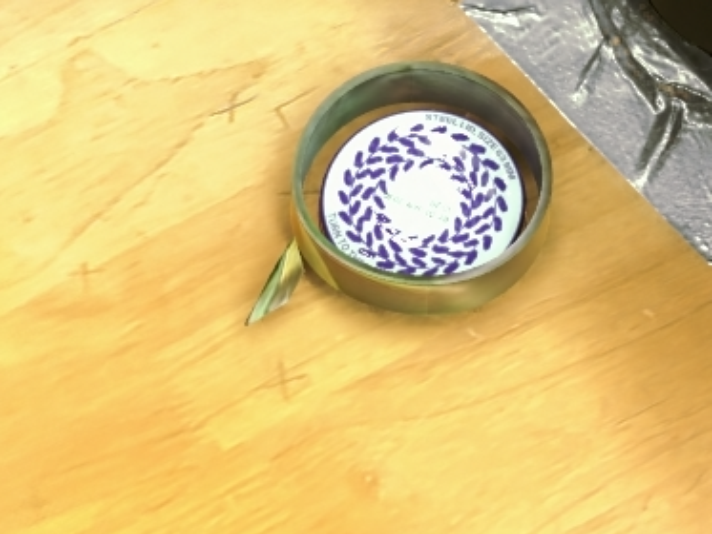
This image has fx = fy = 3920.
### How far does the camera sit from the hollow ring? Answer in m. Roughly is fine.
1.2

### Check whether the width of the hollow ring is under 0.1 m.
Yes

